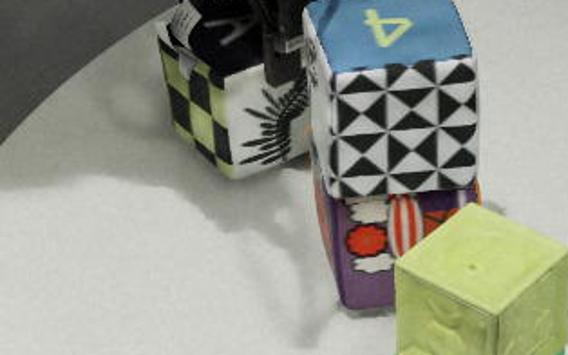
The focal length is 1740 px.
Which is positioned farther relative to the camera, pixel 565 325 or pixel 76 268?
pixel 76 268

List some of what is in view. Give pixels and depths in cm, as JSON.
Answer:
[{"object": "light green block", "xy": [500, 297], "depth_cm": 70.5}, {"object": "patterned cube", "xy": [402, 111], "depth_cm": 85.6}]

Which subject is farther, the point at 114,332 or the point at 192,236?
the point at 192,236

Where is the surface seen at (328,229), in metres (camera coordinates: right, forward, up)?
(0.023, 0.920, -0.027)

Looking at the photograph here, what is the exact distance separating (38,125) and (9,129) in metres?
1.125

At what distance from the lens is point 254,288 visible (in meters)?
0.961

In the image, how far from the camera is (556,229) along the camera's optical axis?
0.991 metres

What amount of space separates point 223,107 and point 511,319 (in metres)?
0.332

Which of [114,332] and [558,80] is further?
[558,80]

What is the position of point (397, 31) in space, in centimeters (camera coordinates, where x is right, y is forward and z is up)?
(5.6, 86.6, 7.2)

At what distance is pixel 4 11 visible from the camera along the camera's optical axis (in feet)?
6.935

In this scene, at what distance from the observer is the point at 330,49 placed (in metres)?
0.857

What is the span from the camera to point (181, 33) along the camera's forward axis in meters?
0.994

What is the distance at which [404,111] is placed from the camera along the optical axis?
85.6cm

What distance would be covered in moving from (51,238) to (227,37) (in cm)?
15.5

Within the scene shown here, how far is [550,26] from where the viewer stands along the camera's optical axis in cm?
116.2

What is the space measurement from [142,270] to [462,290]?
1.018 feet

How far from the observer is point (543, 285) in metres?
0.721
